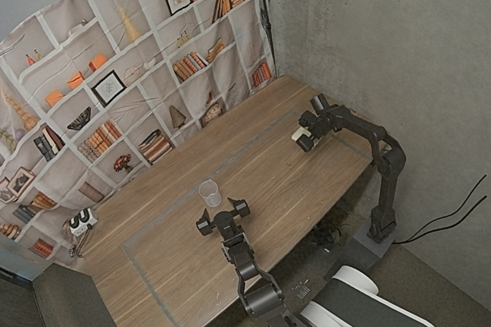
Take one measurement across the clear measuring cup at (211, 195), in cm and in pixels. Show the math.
Actual size ≈ 11.0 cm
Edge pixels: (204, 181), (216, 206)
Size in pixels = √((216 - 204)² + (206 - 181)²) = 28 px
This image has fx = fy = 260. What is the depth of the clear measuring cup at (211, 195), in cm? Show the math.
Distance = focal length × actual size / size in pixels = 260 × 11.0 / 28 = 102.1 cm
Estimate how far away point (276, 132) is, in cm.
126.0
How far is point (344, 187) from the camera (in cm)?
104.0
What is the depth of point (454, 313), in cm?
123.8
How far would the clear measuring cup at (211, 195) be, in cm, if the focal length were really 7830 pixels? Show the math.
Distance = focal length × actual size / size in pixels = 7830 × 11.0 / 28 = 3076.1 cm
